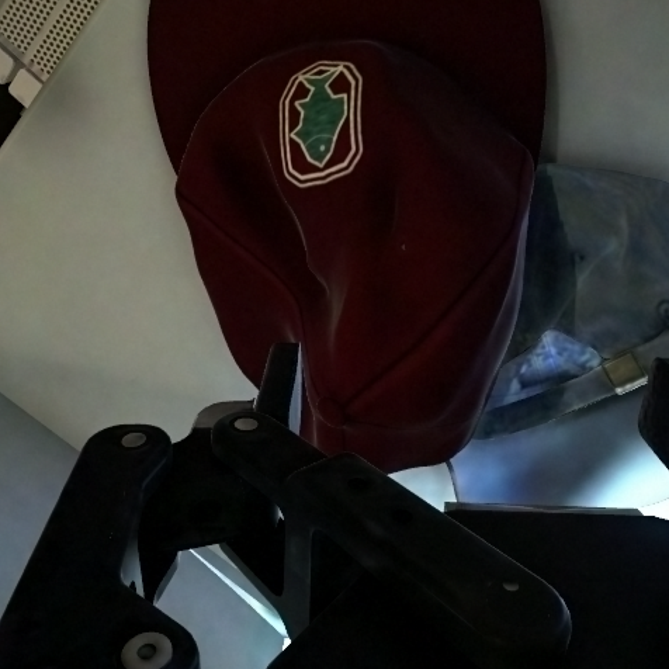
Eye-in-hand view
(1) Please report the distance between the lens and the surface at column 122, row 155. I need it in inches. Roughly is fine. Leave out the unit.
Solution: 13
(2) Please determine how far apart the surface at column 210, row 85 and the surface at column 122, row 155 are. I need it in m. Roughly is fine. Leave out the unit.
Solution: 0.07
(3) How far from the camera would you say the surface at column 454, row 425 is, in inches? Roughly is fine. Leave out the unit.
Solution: 11
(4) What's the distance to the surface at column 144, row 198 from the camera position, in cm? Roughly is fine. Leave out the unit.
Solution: 35
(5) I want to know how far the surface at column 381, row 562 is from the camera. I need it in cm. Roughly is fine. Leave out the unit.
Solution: 8
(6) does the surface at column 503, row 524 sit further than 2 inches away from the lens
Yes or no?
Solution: Yes
